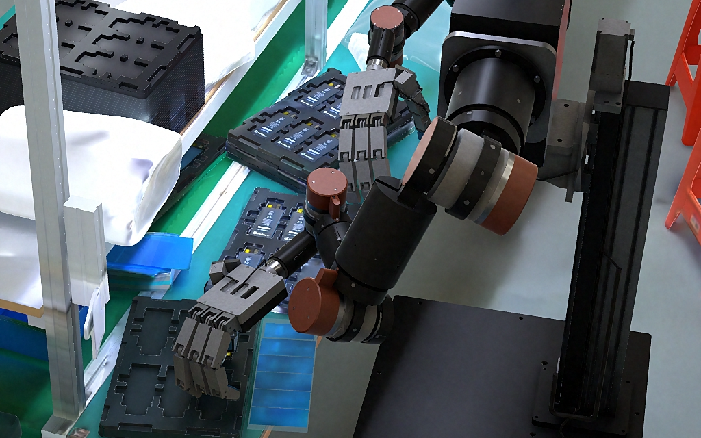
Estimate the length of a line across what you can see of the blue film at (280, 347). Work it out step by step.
Real size ≈ 9.6 cm
Edges: (260, 346), (314, 349)
Size in the image = sqrt((314 - 260)^2 + (349 - 346)^2) = 54 px
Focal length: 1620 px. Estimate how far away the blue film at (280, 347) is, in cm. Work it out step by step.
Depth = focal length * real size / size in the image = 1620 * 9.6 / 54 = 288.0 cm
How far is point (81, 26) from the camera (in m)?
2.940
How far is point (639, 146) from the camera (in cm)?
286.1
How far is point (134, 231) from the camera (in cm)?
265.6
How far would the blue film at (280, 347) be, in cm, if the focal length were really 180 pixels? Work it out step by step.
Depth = focal length * real size / size in the image = 180 * 9.6 / 54 = 32.0 cm
